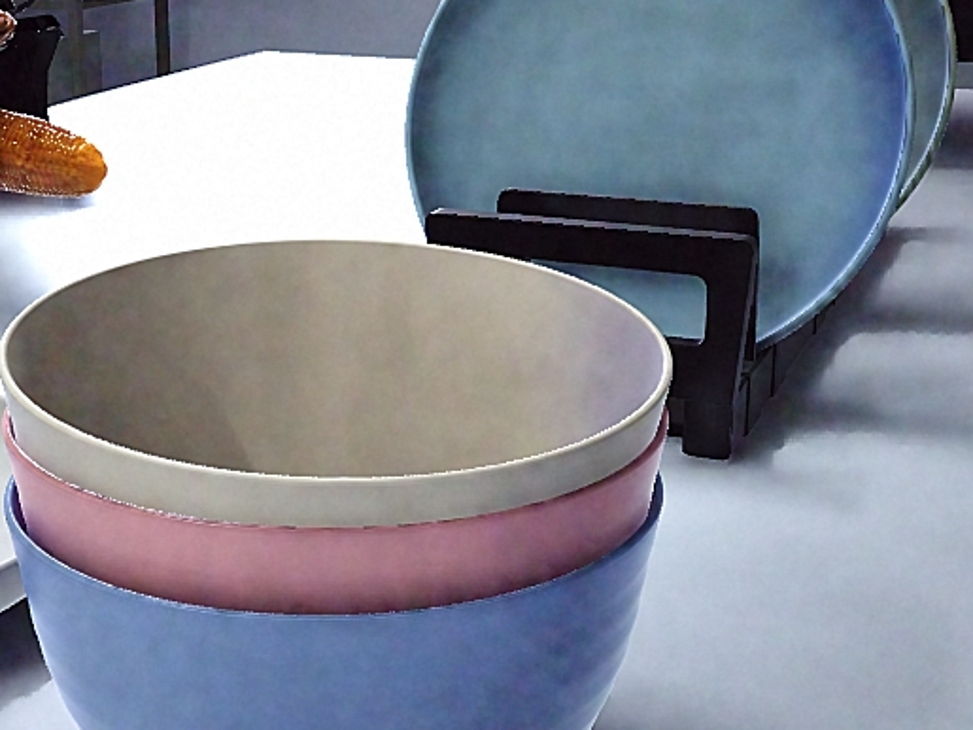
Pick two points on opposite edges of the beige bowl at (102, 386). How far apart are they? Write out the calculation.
Actual size ≈ 14.2 cm
Edges: (2, 382), (670, 382)
Apparent size = 670 - 2 = 668 px
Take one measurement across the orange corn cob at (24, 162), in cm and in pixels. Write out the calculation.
Actual size ≈ 4.6 cm
Edges: (17, 192), (35, 117)
Apparent size = √((35 - 17)² + (192 - 117)²) = 77 px
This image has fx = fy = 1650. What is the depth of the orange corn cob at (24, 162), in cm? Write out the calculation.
Depth = focal length · actual size / apparent size = 1650 · 4.6 / 77 = 98.6 cm
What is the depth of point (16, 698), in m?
0.413
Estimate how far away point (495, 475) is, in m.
0.291
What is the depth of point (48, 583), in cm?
32.0
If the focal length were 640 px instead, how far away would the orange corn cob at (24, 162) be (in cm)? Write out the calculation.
Depth = focal length · actual size / apparent size = 640 · 4.6 / 77 = 38.2 cm
